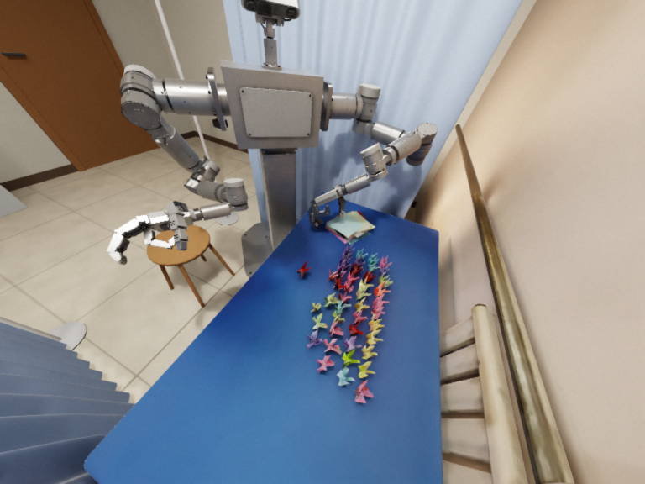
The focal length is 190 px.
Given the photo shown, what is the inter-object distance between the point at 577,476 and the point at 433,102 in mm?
1060

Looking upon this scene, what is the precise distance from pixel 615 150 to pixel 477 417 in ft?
2.310

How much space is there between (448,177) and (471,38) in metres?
1.202

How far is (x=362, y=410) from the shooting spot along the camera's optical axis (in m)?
0.478

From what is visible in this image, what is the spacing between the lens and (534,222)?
55.2 centimetres

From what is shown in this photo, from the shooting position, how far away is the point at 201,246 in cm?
113.4

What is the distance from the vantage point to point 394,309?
0.679 metres

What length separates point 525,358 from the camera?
1.201 ft

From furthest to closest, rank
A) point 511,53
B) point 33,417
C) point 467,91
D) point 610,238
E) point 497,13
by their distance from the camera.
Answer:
point 511,53
point 467,91
point 497,13
point 33,417
point 610,238

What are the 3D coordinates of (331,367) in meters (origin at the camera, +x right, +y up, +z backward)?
(0.025, -0.360, -0.534)

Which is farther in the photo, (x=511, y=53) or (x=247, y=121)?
(x=511, y=53)

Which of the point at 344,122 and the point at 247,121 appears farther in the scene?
the point at 344,122

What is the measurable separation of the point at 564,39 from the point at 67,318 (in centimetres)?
299.3

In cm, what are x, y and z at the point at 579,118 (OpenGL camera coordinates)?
(75.5, 36.2, -54.9)

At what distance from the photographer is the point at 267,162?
0.771 m

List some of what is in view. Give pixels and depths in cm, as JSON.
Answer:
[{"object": "pale mint paper square", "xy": [348, 225], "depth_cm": 90.1}]

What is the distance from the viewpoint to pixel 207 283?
1458mm

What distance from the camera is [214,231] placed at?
1840 mm
